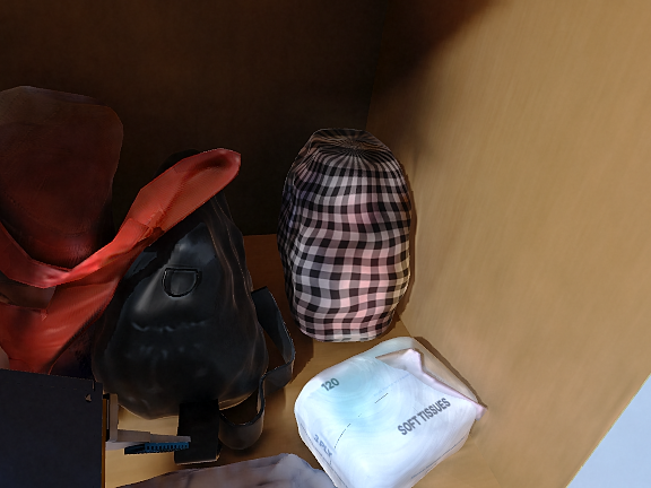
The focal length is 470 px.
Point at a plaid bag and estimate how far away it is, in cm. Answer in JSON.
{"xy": [365, 207], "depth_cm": 47.8}
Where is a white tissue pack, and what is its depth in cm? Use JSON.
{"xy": [373, 419], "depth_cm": 38.6}
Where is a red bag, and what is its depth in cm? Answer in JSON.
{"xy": [26, 286], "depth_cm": 34.5}
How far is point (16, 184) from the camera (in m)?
0.338
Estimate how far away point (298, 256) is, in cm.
50.3
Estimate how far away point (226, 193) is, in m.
0.667
